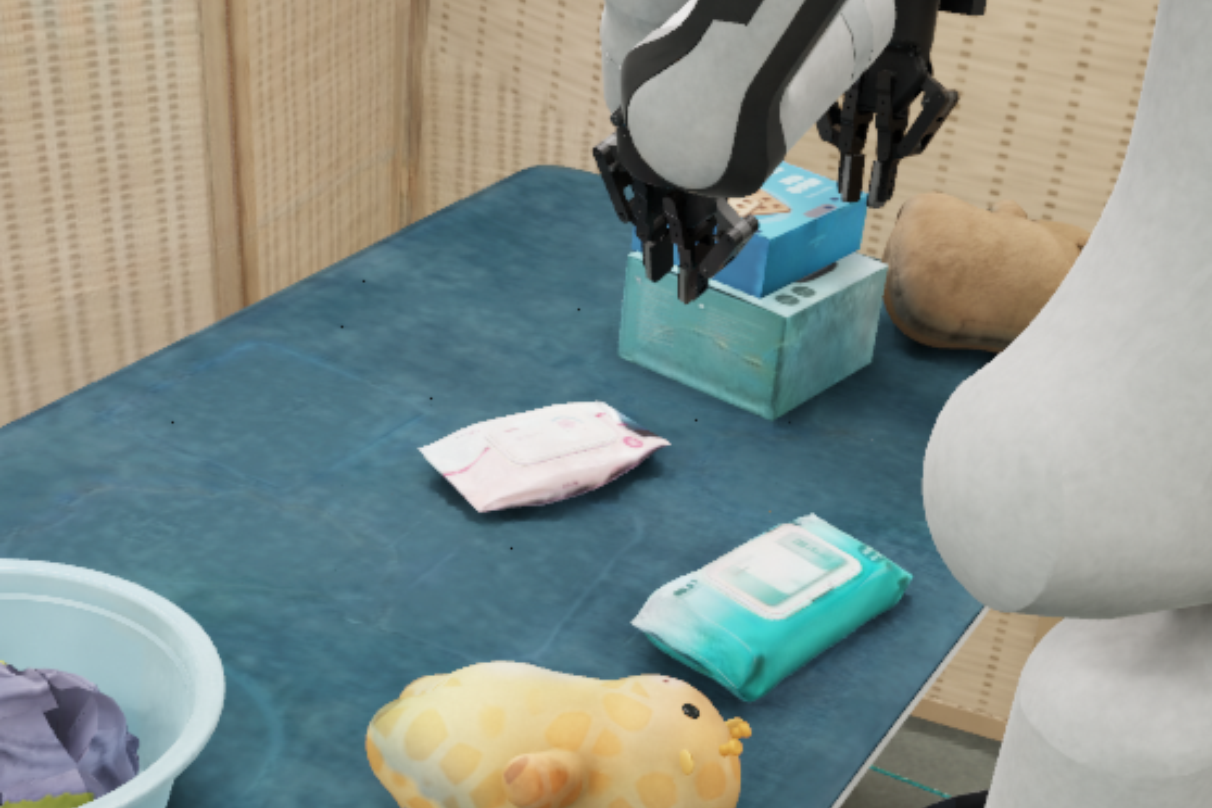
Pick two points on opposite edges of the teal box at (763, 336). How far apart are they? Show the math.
True span ≈ 22.6 cm
Edges: (619, 336), (875, 336)
Span in pixels = 875 - 619 = 256 px
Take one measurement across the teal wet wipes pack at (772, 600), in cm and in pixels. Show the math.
True span ≈ 9.5 cm
Edges: (736, 548), (812, 658)
Span in pixels = sqrt((812 - 736)^2 + (658 - 548)^2) = 134 px
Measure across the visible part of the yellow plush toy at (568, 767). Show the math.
True span ≈ 20.2 cm
Edges: (369, 762), (740, 772)
Span in pixels = sqrt((740 - 369)^2 + (772 - 762)^2) = 371 px
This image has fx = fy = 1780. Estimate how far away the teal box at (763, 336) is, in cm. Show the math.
Distance = focal length * true span / span in pixels = 1780 * 22.6 / 256 = 157.1 cm
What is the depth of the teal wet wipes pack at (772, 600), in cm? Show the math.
Distance = focal length * true span / span in pixels = 1780 * 9.5 / 134 = 126.2 cm
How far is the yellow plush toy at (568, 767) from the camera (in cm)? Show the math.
Distance = focal length * true span / span in pixels = 1780 * 20.2 / 371 = 96.9 cm
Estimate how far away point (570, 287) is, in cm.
165.8
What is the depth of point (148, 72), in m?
1.842
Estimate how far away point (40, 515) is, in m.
1.240
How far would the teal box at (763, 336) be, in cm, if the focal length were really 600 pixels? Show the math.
Distance = focal length * true span / span in pixels = 600 * 22.6 / 256 = 53.0 cm
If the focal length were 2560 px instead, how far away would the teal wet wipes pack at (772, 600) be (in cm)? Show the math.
Distance = focal length * true span / span in pixels = 2560 * 9.5 / 134 = 181.5 cm
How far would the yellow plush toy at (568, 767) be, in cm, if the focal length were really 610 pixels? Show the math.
Distance = focal length * true span / span in pixels = 610 * 20.2 / 371 = 33.2 cm
